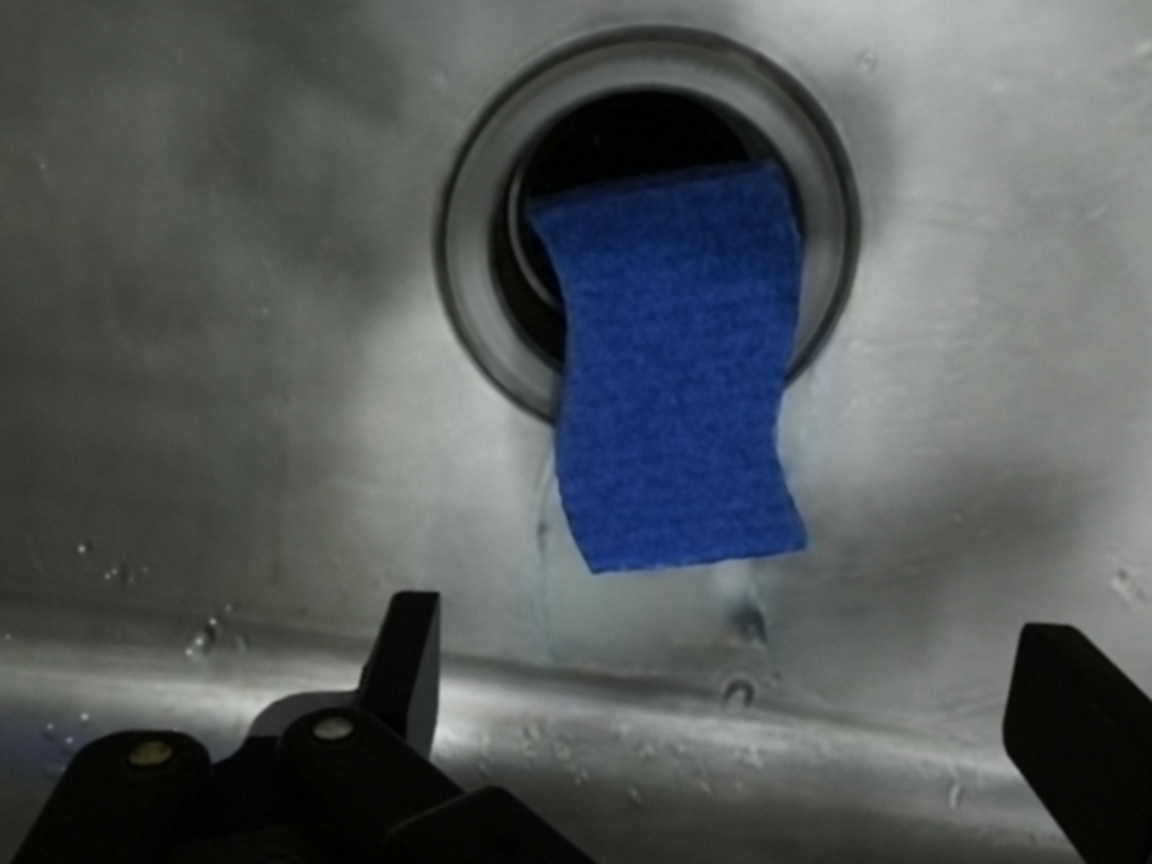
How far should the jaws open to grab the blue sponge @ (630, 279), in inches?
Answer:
Around 2.5 in.
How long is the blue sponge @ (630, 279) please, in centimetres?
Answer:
Around 11.4 cm.
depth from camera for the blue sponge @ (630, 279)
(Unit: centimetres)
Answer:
Around 27.7 cm.
